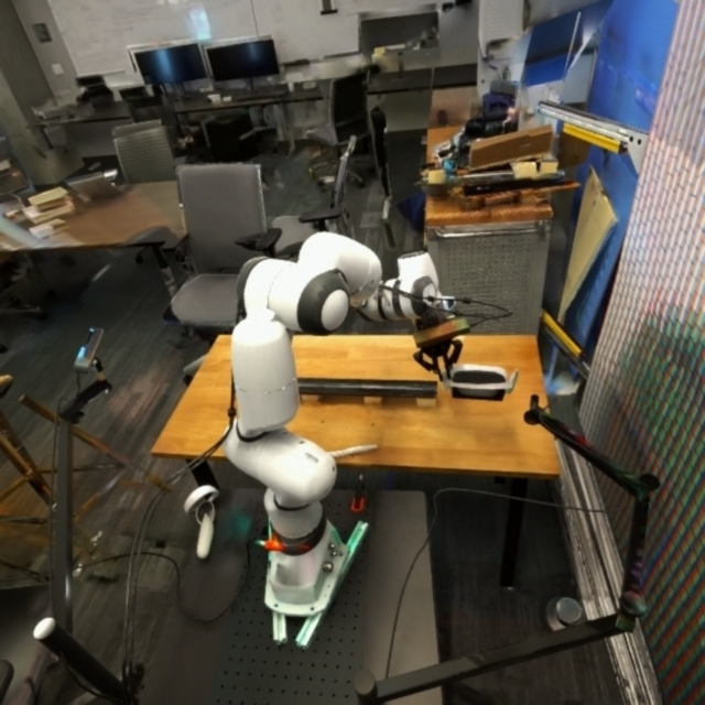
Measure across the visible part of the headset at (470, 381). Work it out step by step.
Real span ≈ 18.8 cm
Opposite edges: (442, 380), (514, 384)
Span in pixels = sqrt((514 - 442)^2 + (384 - 380)^2) = 72 px
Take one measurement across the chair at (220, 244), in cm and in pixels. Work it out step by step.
Real span ≈ 88.0 cm
Opposite edges: (207, 325), (234, 163)
Span in pixels = sqrt((234 - 207)^2 + (325 - 163)^2) = 164 px
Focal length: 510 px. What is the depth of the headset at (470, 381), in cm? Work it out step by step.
Depth = focal length * real span / span in pixels = 510 * 18.8 / 72 = 133.2 cm
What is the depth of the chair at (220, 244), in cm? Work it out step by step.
Depth = focal length * real span / span in pixels = 510 * 88.0 / 164 = 273.7 cm
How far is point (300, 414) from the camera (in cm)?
163.6
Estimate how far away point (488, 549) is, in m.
1.976
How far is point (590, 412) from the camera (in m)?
2.060
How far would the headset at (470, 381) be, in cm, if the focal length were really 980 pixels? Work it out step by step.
Depth = focal length * real span / span in pixels = 980 * 18.8 / 72 = 255.9 cm
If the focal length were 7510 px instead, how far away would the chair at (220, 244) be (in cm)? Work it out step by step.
Depth = focal length * real span / span in pixels = 7510 * 88.0 / 164 = 4029.8 cm
